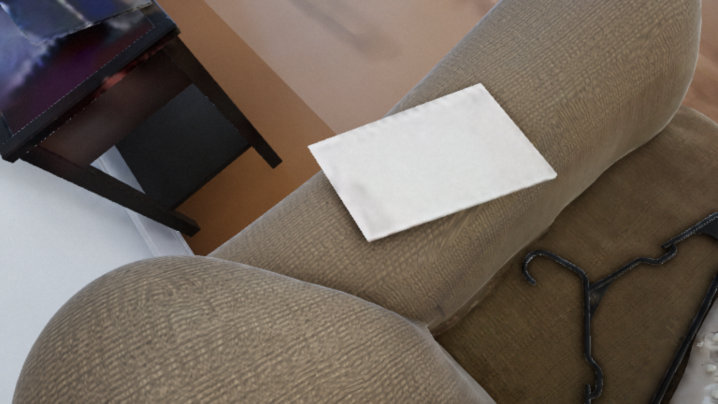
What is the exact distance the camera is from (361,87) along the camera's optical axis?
4.572 ft

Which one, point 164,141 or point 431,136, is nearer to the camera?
point 431,136

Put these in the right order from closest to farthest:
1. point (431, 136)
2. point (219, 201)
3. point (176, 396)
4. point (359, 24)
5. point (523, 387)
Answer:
point (176, 396), point (431, 136), point (523, 387), point (219, 201), point (359, 24)

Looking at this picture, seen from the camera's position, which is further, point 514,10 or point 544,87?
point 514,10

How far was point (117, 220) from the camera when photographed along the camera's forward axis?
1.094 metres

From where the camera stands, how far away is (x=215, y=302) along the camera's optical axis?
305 mm

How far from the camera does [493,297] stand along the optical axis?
2.089 ft

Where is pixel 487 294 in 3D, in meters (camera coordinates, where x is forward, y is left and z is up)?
(0.636, -0.200, -0.143)

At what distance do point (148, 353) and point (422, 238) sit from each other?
0.272m

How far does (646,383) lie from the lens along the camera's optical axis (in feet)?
1.803

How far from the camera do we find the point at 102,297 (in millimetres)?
291

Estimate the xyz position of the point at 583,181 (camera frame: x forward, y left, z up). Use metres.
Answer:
(0.602, -0.331, 0.030)

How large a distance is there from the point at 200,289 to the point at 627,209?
0.632 m

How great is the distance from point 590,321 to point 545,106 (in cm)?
32.8

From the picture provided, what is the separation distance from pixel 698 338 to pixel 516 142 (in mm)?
400

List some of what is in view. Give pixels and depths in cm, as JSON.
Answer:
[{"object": "black hanger", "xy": [595, 289], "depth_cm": 59.6}, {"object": "white rectangular slab", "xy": [479, 165], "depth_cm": 41.2}]

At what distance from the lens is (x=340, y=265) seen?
0.422m

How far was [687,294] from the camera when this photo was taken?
1.885ft
